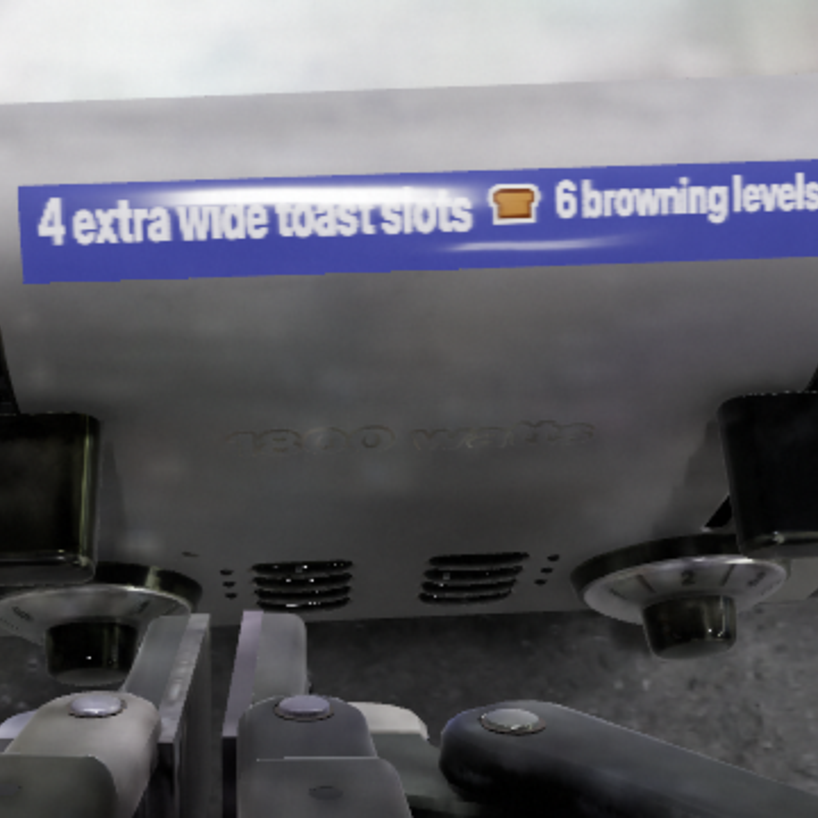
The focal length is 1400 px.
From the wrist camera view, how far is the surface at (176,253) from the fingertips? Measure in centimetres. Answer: My estimate: 7.5 centimetres.
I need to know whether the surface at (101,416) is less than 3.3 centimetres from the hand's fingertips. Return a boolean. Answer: false
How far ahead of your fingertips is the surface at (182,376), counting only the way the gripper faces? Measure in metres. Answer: 0.060 metres more.
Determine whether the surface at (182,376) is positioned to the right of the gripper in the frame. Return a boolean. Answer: false
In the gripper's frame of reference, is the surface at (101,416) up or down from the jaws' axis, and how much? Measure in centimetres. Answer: It's 2.7 centimetres up.
